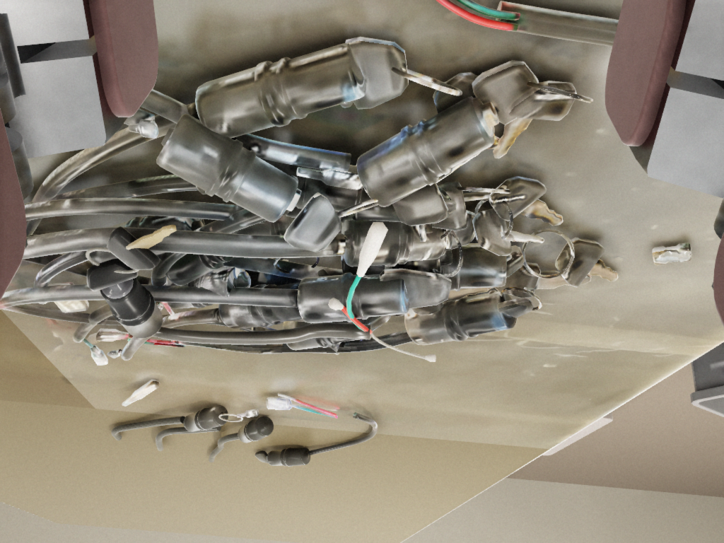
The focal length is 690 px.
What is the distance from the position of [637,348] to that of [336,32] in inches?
14.06

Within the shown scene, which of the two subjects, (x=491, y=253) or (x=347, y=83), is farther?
(x=491, y=253)

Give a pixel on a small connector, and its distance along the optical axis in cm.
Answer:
(668,254), 36.6 cm

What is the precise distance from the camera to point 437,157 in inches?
10.34

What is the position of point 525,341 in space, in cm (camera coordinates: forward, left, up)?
(50.1, -12.0, -5.1)

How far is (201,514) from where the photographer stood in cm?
158.6

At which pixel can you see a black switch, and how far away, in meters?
(196, 162), 0.259 meters

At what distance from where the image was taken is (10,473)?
4.021 ft

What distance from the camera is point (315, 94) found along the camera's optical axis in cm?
24.8

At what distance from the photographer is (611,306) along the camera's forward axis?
1.440ft

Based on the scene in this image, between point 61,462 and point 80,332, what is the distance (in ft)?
2.351

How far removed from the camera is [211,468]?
1049 mm

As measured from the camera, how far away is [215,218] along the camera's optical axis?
0.317m

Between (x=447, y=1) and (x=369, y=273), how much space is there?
16.6cm

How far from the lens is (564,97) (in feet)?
0.850

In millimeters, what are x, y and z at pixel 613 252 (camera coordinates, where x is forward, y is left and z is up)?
(377, -138, 11)

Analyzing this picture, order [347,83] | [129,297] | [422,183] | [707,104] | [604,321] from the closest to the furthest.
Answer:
[707,104], [347,83], [422,183], [129,297], [604,321]

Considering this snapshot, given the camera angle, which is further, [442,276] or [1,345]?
[1,345]

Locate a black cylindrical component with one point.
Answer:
(128, 310)

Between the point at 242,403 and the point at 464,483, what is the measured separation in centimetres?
46.0
